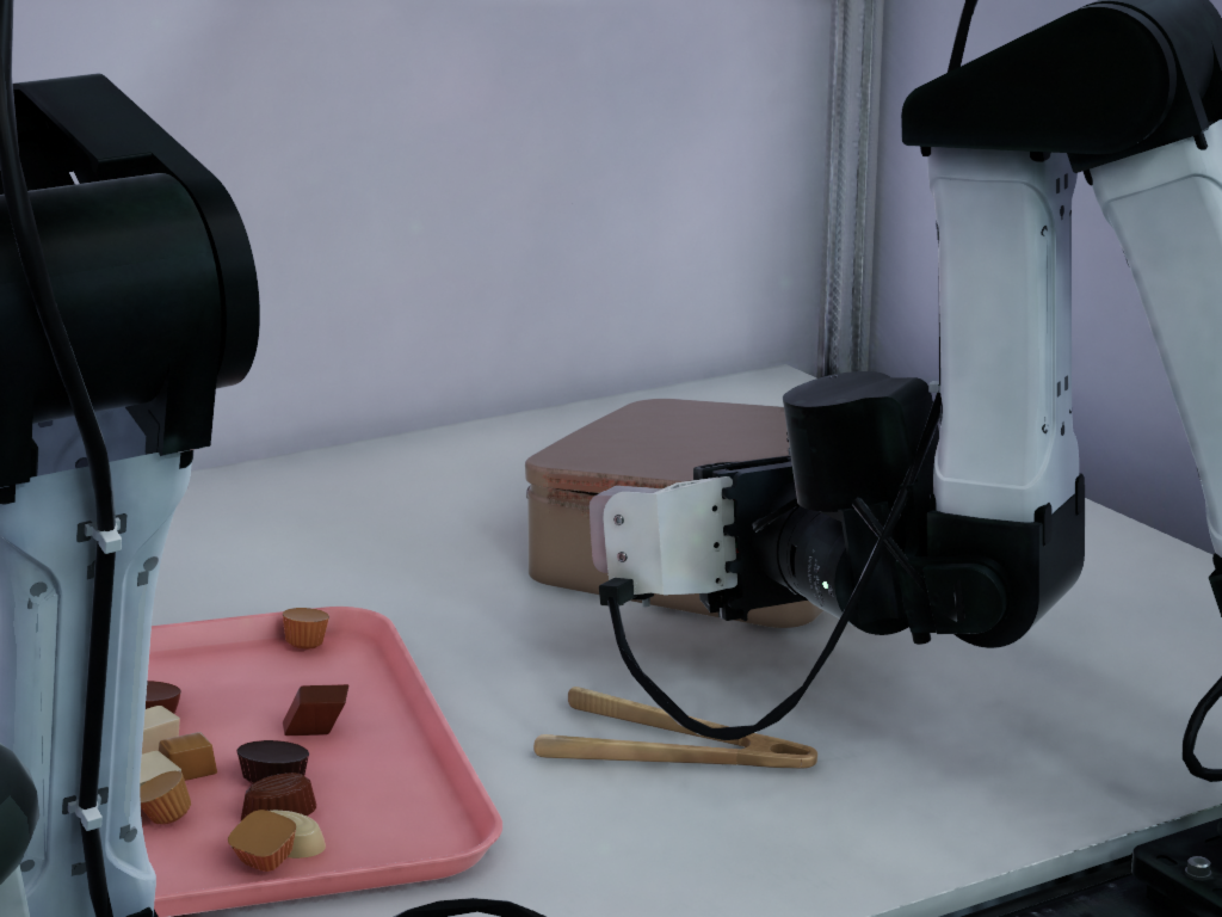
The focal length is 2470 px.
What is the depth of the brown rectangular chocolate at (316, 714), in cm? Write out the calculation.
Actual size ≈ 2.6 cm
Edges: (316, 685), (316, 735)
Size in the image = 735 - 685 = 50 px
Depth = focal length × actual size / size in the image = 2470 × 2.6 / 50 = 128.4 cm
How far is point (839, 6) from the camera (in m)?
1.84
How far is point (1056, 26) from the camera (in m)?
1.06
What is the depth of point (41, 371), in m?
0.65
